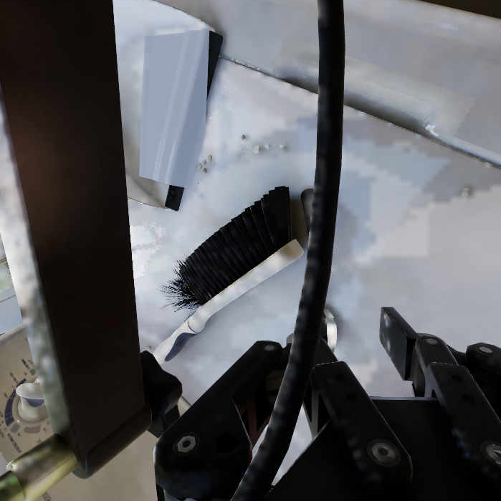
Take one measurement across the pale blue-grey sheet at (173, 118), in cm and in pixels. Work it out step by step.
True span ~ 16.4 cm
Opposite edges: (170, 184), (177, 33)
Span in the image = sqrt((177 - 170)**2 + (184 - 33)**2) = 151 px
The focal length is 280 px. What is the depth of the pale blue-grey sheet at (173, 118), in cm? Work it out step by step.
Depth = focal length * true span / span in the image = 280 * 16.4 / 151 = 30.4 cm
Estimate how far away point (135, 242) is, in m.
0.40
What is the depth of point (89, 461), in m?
0.10
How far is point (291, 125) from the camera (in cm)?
26.3
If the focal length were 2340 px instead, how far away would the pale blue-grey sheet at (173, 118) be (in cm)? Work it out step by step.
Depth = focal length * true span / span in the image = 2340 * 16.4 / 151 = 254.1 cm
